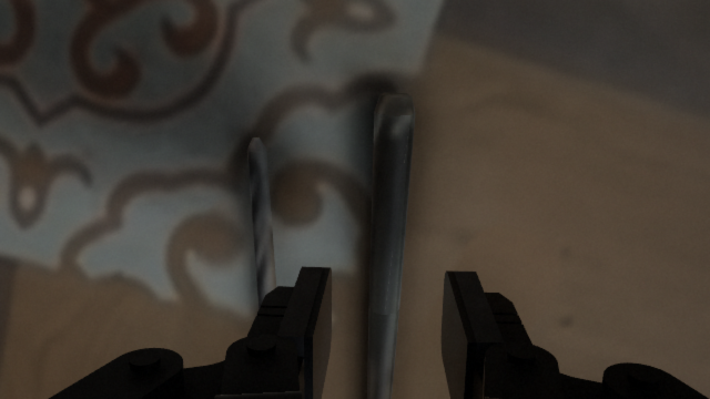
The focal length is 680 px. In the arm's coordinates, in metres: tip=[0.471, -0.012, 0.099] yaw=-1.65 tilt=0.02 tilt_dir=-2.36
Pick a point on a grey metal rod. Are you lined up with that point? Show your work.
Grey metal rod: pixel (384, 212)
Spot straight below the gripper: (385, 269)
Offset right in the image: about 0.000 m
Offset up in the image: about 0.016 m
Image right, in the arm's axes = (cos(yaw), sin(yaw)) = (cos(-1.65), sin(-1.65)) = (-0.079, -0.997)
Image up, in the arm's axes = (-sin(yaw), cos(yaw)) = (0.997, -0.079)
Move = offset right * image right + offset up * image up = 0.000 * (-0.079, -0.997) + 0.016 * (0.997, -0.079) = (0.016, -0.001) m
New position = tip + move = (0.471, -0.012) + (0.016, -0.001) = (0.487, -0.013) m
Distance to move = sqrt(0.016^2 + (-0.001)^2) = 0.016 m
Lined up (within 0.02 m)? 0.016 < 0.02, so yes
